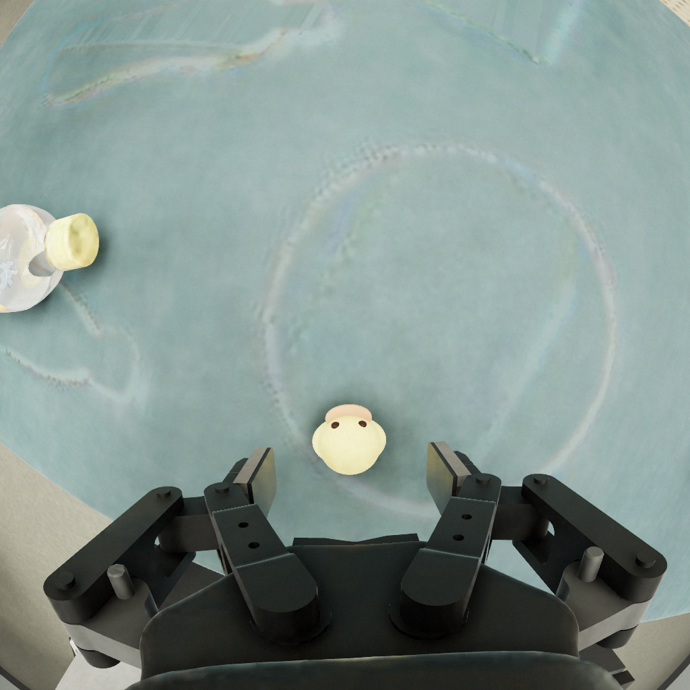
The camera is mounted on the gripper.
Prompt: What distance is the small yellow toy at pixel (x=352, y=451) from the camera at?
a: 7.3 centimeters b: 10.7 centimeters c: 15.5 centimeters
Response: c

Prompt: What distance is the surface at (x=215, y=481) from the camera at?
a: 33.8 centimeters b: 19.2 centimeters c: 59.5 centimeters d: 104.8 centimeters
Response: b

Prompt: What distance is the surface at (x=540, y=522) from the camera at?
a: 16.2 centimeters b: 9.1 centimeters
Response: b

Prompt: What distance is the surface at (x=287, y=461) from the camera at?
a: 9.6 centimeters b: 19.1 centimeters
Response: b

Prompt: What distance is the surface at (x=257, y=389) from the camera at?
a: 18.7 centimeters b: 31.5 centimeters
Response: a

